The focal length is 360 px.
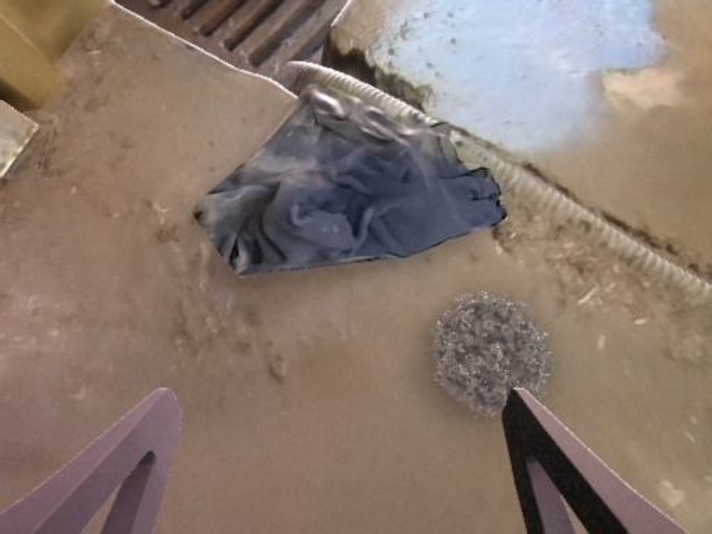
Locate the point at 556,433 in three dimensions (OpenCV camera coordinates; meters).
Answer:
(0.045, 0.037, 0.081)

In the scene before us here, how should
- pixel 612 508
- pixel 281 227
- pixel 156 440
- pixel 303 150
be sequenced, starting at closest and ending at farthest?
pixel 612 508 < pixel 156 440 < pixel 281 227 < pixel 303 150

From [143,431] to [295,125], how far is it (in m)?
0.259

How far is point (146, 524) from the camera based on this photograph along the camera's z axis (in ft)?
0.294

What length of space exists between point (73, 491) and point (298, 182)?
21.5 centimetres

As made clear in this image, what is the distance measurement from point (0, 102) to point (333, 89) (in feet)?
0.844

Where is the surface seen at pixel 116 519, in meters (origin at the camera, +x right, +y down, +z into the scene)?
(-0.056, 0.059, 0.086)

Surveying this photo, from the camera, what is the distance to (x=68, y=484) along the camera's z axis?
0.223 feet

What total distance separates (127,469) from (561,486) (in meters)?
0.094

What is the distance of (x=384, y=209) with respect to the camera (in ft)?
0.840

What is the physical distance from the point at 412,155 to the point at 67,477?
25.1 cm

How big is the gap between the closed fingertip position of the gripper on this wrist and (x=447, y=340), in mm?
143

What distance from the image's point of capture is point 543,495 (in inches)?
3.48

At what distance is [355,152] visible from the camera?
0.269 metres

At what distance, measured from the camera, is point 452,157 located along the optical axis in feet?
0.886

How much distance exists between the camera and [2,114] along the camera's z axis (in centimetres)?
28.5

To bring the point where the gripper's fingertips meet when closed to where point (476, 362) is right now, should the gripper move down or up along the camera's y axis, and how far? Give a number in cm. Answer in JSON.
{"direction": "down", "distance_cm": 2.0}

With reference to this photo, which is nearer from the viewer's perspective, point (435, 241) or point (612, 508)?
point (612, 508)

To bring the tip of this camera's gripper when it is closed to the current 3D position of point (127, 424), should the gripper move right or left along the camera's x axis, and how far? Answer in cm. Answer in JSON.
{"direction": "left", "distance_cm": 4.9}

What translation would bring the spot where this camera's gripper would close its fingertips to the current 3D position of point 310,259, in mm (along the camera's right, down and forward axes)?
(-26, -43, 140)

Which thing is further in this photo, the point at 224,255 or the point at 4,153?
the point at 4,153

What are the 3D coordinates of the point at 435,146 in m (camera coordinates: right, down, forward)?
(0.060, -0.090, 0.274)

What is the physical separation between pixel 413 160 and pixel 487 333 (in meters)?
0.129

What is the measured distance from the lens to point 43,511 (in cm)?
6.3

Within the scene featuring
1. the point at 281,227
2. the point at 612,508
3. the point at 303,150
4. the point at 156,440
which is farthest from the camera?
the point at 303,150

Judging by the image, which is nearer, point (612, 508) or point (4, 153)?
point (612, 508)

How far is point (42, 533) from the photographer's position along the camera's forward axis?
61 millimetres
